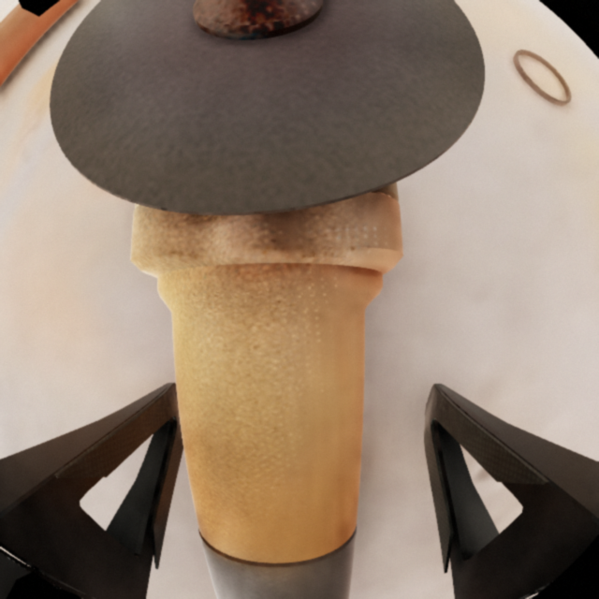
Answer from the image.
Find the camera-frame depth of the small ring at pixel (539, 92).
That's 0.142 meters.

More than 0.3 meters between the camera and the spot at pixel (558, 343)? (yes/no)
no

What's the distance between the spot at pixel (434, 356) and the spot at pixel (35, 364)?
I'd say 0.219 meters.

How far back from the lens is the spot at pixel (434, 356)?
About 0.131 meters from the camera.

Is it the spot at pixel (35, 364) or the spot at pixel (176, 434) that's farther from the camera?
Looks like the spot at pixel (35, 364).

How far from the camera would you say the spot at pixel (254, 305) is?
The depth is 0.063 meters.

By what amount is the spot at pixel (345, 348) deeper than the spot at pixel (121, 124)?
That's about 0.025 meters.

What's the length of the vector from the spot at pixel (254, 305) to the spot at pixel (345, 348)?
Close to 0.023 meters.

